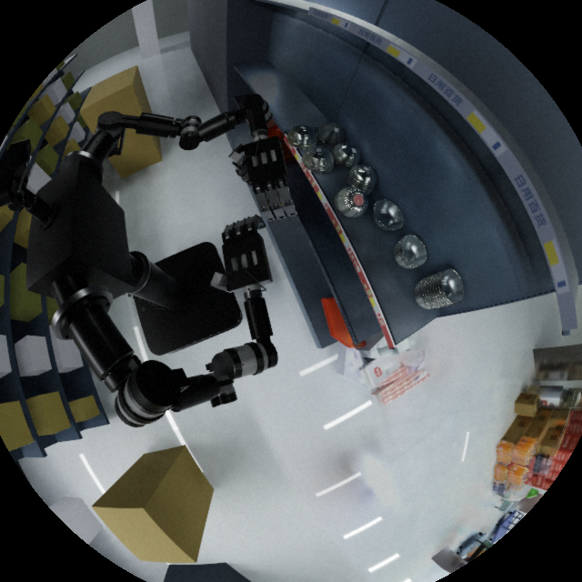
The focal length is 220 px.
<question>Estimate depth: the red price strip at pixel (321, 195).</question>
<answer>It's 0.94 metres away.</answer>
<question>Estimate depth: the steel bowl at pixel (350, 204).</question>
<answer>It's 0.85 metres away.</answer>
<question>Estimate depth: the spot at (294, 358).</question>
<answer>It's 1.64 metres away.</answer>
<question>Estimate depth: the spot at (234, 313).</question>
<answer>It's 1.27 metres away.</answer>
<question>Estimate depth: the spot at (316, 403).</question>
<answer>It's 1.59 metres away.</answer>
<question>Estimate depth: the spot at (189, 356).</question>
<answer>It's 1.52 metres away.</answer>
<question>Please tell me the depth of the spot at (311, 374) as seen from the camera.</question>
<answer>1.64 metres from the camera.</answer>
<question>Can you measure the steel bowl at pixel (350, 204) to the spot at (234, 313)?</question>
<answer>I get 0.86 metres.</answer>
